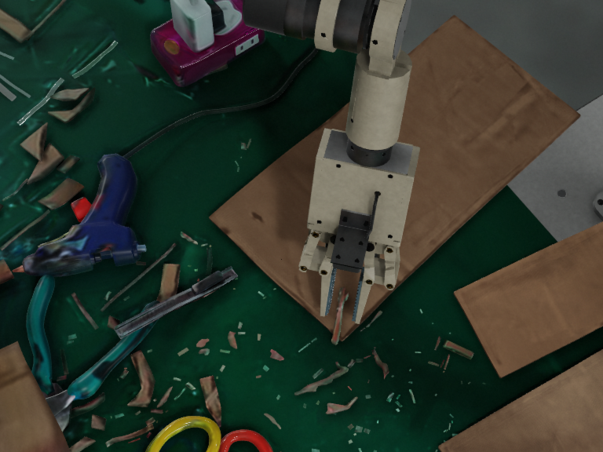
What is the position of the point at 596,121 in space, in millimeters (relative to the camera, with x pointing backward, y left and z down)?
(-1798, -401, -143)

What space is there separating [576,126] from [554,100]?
472 millimetres

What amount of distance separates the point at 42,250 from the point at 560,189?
783mm

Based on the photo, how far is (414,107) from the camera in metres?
1.34

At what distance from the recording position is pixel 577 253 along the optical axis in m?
1.27

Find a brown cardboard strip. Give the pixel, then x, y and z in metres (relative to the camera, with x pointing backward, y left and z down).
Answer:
(509, 301), at (-1.244, -0.196, 0.071)

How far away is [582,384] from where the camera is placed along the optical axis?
120.6cm

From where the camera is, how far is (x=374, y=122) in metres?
1.03

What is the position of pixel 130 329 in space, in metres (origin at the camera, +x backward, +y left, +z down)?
(-1.202, 0.155, 0.094)

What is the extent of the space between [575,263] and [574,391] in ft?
0.43

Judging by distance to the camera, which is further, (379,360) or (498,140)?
(498,140)

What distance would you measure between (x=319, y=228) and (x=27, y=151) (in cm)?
34.5

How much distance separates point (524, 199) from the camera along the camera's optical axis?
5.721 feet

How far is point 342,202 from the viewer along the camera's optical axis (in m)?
1.10

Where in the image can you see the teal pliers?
(100, 368)

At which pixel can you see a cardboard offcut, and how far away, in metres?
[169,281], 1.245 metres

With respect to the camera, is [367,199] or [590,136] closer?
[367,199]

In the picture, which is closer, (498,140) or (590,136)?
(498,140)

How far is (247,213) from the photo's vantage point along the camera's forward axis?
1.27 meters

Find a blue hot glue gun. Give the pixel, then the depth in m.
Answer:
(115, 205), 1.256 m

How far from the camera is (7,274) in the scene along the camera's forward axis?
1.24 metres
